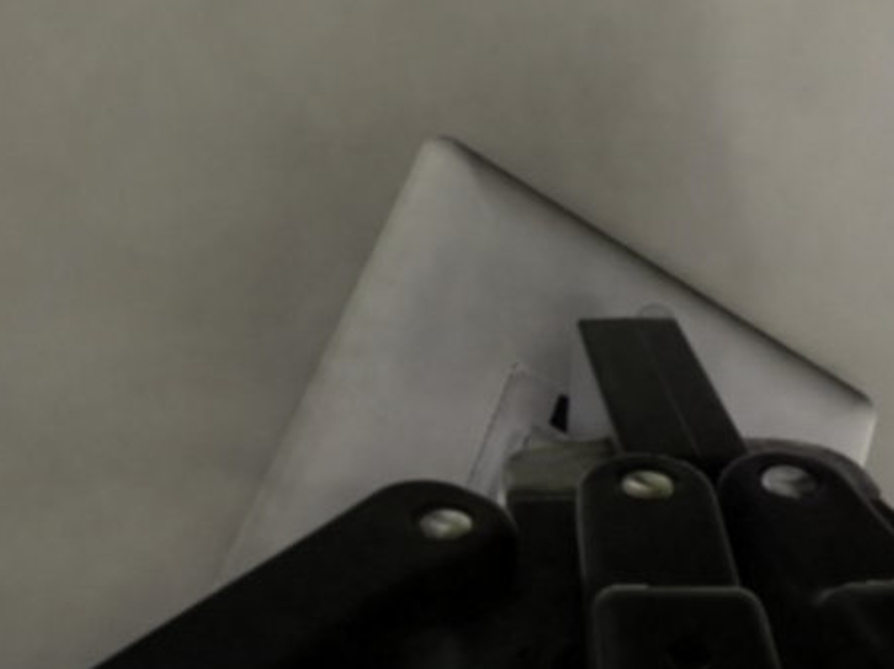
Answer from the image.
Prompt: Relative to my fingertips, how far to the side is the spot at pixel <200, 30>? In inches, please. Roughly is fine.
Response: For the spot at pixel <200, 30>: 2 in to the left.

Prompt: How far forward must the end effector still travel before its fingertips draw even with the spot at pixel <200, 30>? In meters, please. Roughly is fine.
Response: Approximately 0.03 m.

